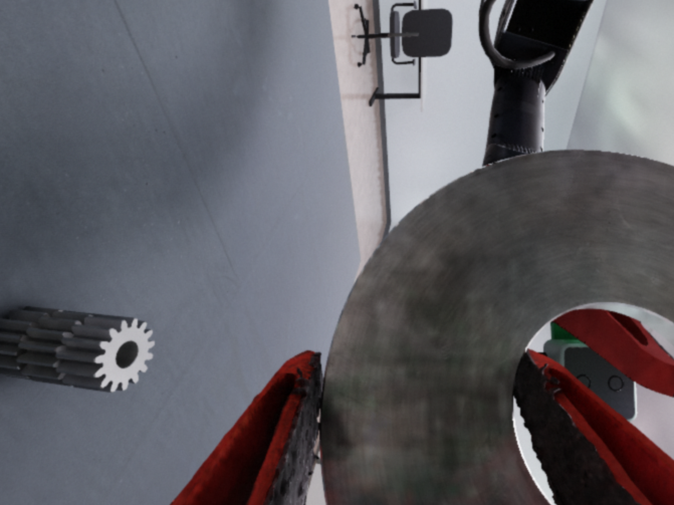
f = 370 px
The silver planetary gear located at (38, 362), left or right of the fingertips, and how much, in metres?
Answer:
0.20 meters left
how far in front of the tool tip is the silver planetary gear located at (38, 362), along the approach
(Unit: metres)
Answer:
0.09 meters
